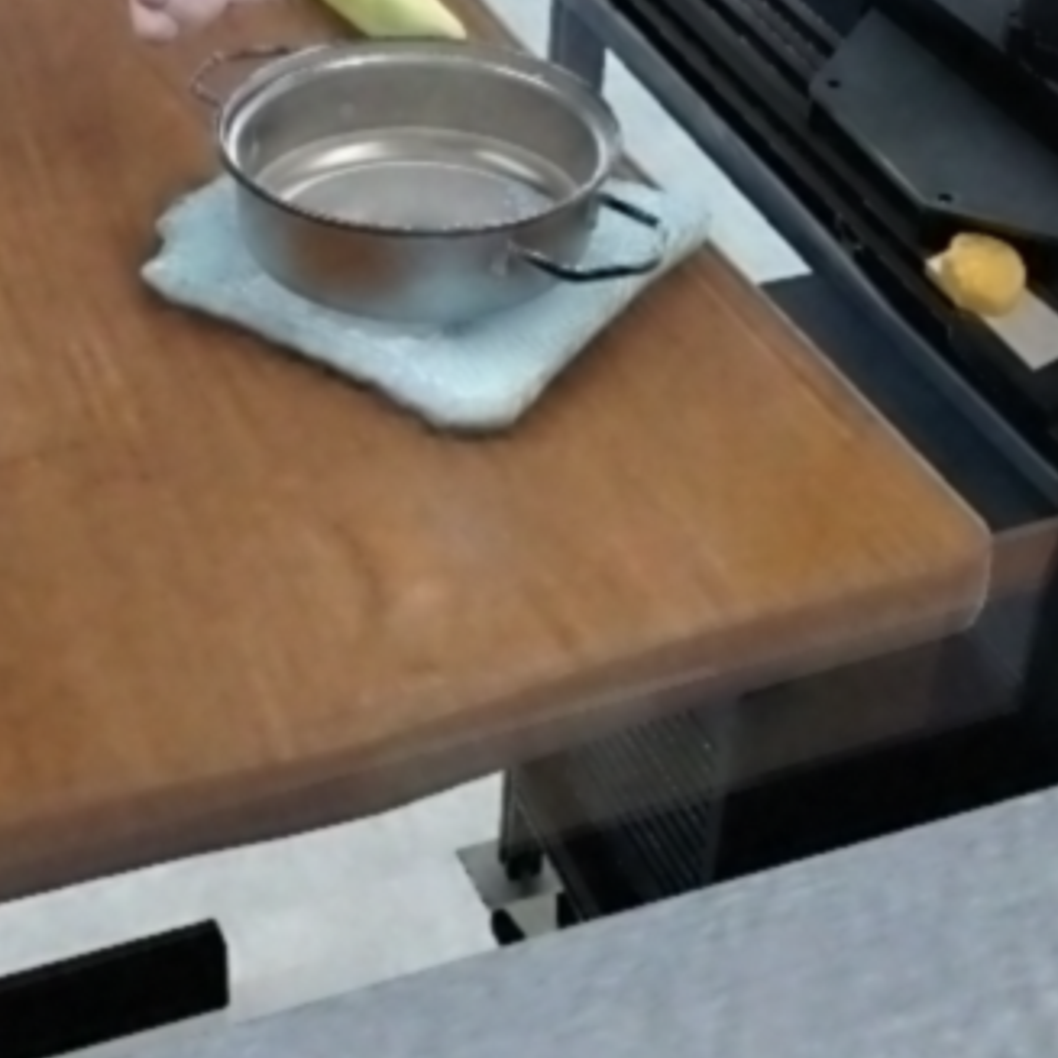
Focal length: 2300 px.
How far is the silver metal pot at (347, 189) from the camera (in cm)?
55.4
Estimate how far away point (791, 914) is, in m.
0.31
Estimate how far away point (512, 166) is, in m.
0.61
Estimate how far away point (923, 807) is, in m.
1.09
